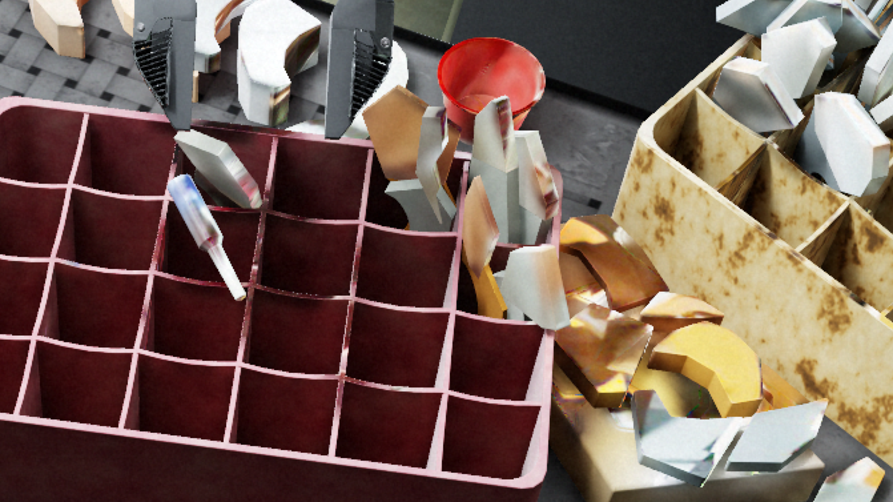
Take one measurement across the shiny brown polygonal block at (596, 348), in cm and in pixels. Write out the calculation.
Actual size ~ 6.6 cm
Endpoints: (578, 391), (613, 310)
Size in the image = sqrt((613 - 578)**2 + (391 - 310)**2) = 88 px
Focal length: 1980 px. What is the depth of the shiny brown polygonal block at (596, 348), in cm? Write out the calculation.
Depth = focal length * actual size / size in the image = 1980 * 6.6 / 88 = 148.5 cm
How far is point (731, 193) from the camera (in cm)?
143.0
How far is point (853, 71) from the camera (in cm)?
147.4
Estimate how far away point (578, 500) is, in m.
1.39
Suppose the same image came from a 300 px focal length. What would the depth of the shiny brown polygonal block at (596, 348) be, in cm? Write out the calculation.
Depth = focal length * actual size / size in the image = 300 * 6.6 / 88 = 22.5 cm
